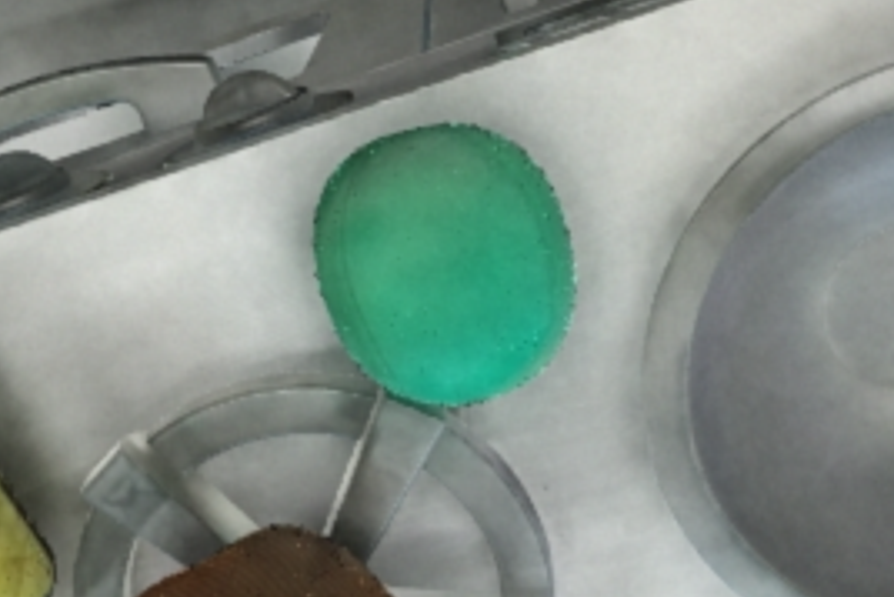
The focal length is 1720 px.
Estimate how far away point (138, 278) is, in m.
0.452
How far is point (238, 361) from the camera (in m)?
0.458
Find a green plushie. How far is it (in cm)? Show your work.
Location: (475, 255)
Edge pixels: (402, 130), (491, 399)
Size in the image = √((491 − 402)² + (399 − 130)²) = 283 px
Actual size ≈ 6.7 cm
Depth = focal length × actual size ÷ size in the image = 1720 × 6.7 ÷ 283 = 40.7 cm
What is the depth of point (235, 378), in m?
0.459
